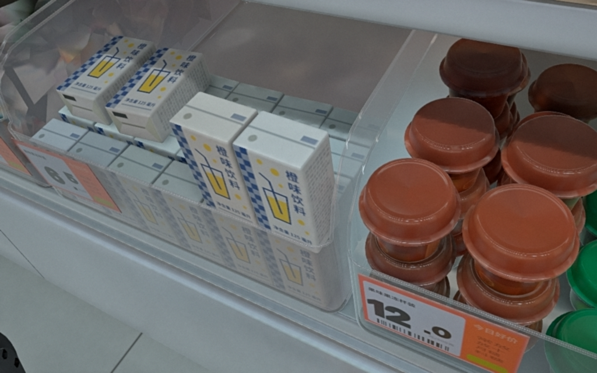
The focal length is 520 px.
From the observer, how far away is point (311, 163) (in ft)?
0.963

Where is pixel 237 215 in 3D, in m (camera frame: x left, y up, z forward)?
(0.044, -0.021, 0.374)

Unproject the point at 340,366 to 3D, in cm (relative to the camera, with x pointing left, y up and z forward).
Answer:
(-4.3, -18.2, 52.2)

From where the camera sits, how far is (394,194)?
0.296 meters

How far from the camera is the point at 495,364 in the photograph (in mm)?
328

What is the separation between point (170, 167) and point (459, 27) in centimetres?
26.8

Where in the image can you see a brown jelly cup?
[402,208]

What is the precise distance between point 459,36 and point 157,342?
0.793 metres

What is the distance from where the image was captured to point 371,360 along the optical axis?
475 millimetres

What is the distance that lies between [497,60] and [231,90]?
234 mm

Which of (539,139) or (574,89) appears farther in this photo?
(574,89)

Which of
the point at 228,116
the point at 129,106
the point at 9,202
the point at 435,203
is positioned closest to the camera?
the point at 435,203

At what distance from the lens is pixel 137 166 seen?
43.2 centimetres

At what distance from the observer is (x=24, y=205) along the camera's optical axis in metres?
0.680

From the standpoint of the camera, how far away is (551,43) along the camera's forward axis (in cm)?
21.9

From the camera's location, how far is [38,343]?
3.004 ft

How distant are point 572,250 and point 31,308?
0.966 meters

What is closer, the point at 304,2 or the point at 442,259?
the point at 304,2
